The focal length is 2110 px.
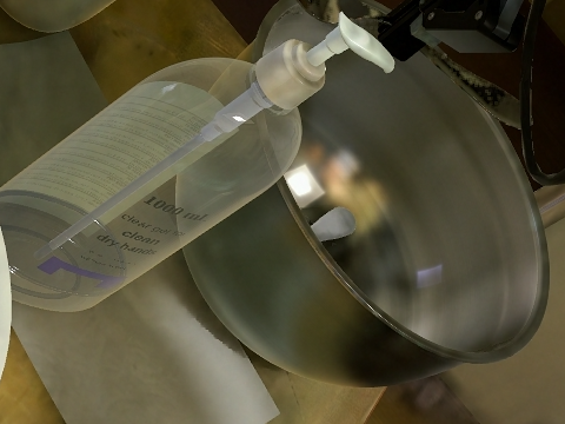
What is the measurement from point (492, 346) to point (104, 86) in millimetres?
293

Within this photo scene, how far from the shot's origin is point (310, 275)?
1192mm

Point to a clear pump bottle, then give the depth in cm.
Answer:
(114, 234), 112.6 cm

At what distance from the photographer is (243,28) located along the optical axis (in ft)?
10.325

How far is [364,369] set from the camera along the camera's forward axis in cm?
124.2

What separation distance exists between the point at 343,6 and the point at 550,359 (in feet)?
6.110

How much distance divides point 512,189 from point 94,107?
0.278 metres

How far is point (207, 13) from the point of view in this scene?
1.449 meters

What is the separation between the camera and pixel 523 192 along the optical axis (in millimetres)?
1369

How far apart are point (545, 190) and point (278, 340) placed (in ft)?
5.420

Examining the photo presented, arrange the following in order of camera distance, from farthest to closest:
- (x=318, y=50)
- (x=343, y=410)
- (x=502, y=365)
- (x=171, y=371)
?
(x=502, y=365), (x=343, y=410), (x=171, y=371), (x=318, y=50)

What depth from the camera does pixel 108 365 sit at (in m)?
1.213

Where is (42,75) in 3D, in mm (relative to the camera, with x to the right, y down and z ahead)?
(-147, -83, 1292)

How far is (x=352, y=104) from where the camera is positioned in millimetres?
1397

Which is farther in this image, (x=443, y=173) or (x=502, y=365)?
(x=502, y=365)

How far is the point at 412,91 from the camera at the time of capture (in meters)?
1.387

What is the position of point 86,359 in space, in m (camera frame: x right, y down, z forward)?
(-0.112, 0.084, 1.202)

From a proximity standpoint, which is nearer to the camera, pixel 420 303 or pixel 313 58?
pixel 313 58
